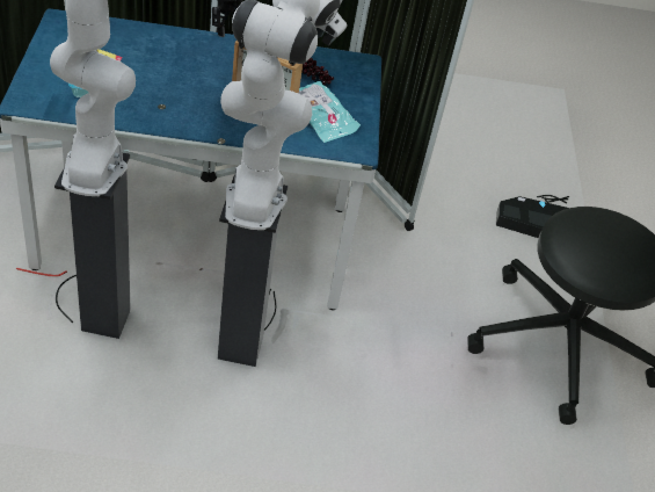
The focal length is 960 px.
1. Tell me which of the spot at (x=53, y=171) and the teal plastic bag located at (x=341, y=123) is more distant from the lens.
spot at (x=53, y=171)
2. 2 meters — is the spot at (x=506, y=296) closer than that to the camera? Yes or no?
No
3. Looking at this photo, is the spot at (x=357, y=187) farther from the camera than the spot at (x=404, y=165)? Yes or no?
No
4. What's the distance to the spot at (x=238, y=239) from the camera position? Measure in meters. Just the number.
2.98
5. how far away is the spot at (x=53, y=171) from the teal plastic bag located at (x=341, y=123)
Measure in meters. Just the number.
1.42
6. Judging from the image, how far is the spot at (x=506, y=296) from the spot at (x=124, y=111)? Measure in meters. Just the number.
1.66
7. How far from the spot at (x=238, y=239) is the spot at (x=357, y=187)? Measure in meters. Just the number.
0.47
